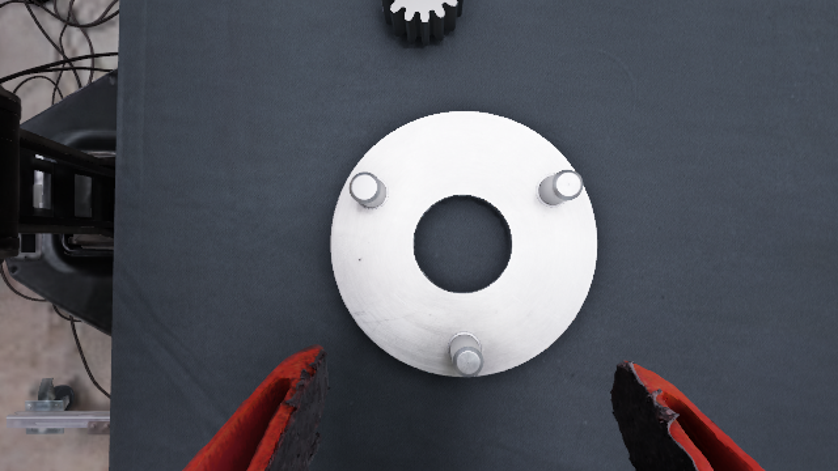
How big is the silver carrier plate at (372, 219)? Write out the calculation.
Real span ~ 13.7 cm
Opposite edges: (329, 244), (596, 244)
Span in pixels = 596 - 329 = 267 px
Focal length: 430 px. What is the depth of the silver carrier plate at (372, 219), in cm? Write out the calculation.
Distance = focal length * real span / span in pixels = 430 * 13.7 / 267 = 22.1 cm
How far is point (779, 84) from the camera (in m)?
0.23
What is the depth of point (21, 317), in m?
1.16
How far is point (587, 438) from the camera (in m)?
0.23
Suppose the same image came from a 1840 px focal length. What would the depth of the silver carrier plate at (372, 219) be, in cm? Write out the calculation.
Distance = focal length * real span / span in pixels = 1840 * 13.7 / 267 = 94.4 cm
